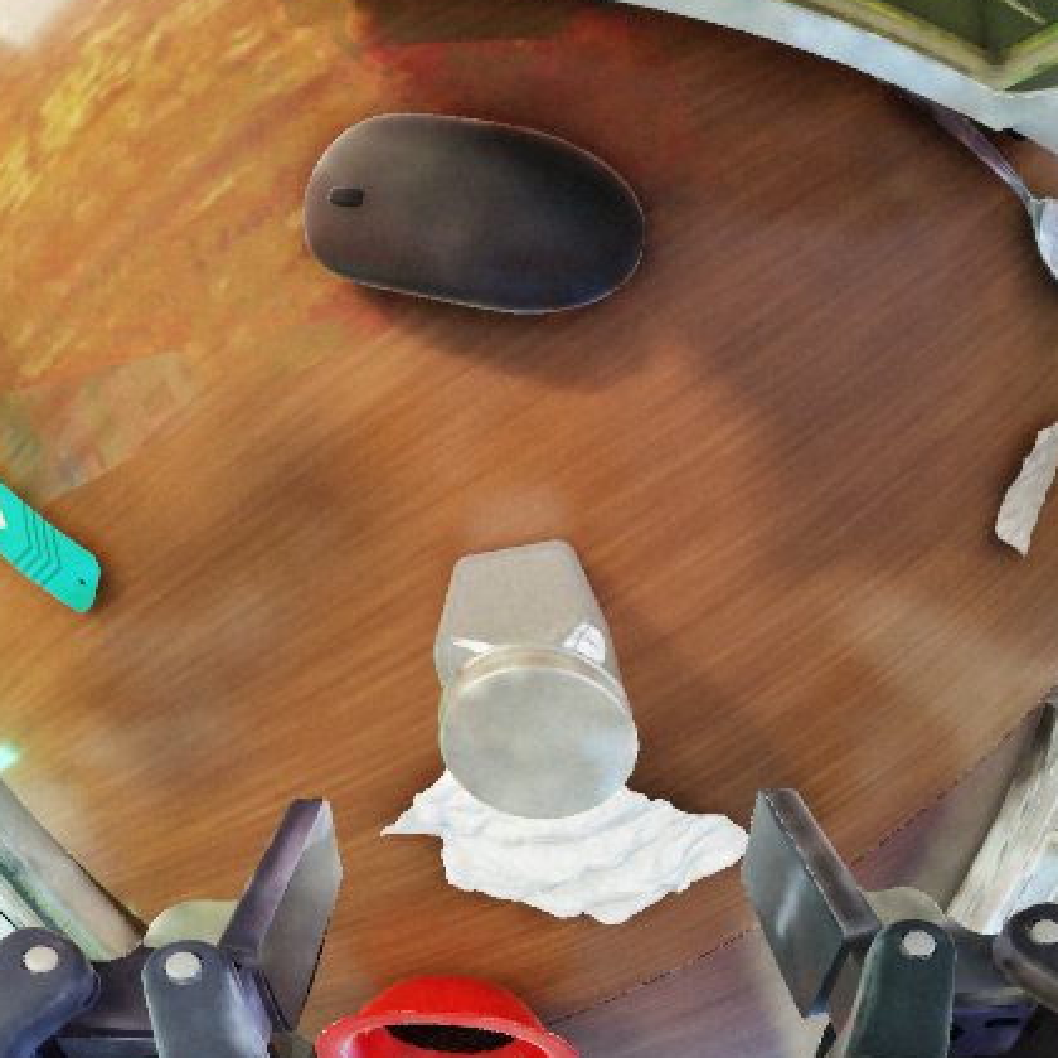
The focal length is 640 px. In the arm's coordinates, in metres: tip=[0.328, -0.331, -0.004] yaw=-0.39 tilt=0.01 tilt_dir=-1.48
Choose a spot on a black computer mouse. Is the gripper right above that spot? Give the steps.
Black computer mouse: at (565, 235)
Where the gripper would land: (537, 737)
Error right in the picture ~ 0.011 m
Error up in the picture ~ 0.121 m
Picture right, in the arm's axes = (cos(yaw), sin(yaw)) = (cos(-0.39), sin(-0.39)) = (0.925, -0.380)
Picture up, in the arm's axes = (-sin(yaw), cos(yaw)) = (0.380, 0.925)
Move = error right * picture right + error up * picture up = 0.011 * (0.925, -0.380) + 0.121 * (0.380, 0.925) = (0.056, 0.108) m
New position = tip + move = (0.328, -0.331) + (0.056, 0.108) = (0.384, -0.223) m
Length of the move = sqrt(0.056**2 + 0.108**2) = 0.122 m
Lined up (within 0.02 m)? 0.122 >= 0.02, so no
